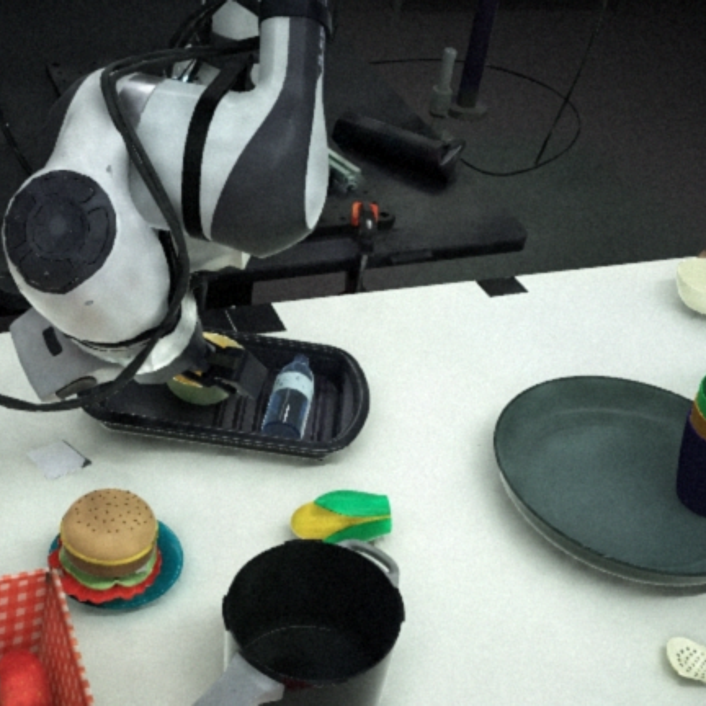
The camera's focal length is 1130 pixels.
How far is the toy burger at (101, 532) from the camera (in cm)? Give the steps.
Physical size ≈ 7.9 cm
Edges: (97, 490), (108, 601)
Size in pixels = sqrt((108 - 97)^2 + (601 - 490)^2) = 112 px
Distance = focal length * physical size / size in pixels = 1130 * 7.9 / 112 = 79.7 cm
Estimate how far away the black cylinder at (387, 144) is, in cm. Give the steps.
Physical size ≈ 16.3 cm
Edges: (333, 131), (459, 162)
Size in pixels = sqrt((459 - 333)^2 + (162 - 131)^2) = 130 px
Distance = focal length * physical size / size in pixels = 1130 * 16.3 / 130 = 141.7 cm
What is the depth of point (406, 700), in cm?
78.4
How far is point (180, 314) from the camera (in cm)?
75.0
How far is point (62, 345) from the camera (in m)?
0.78
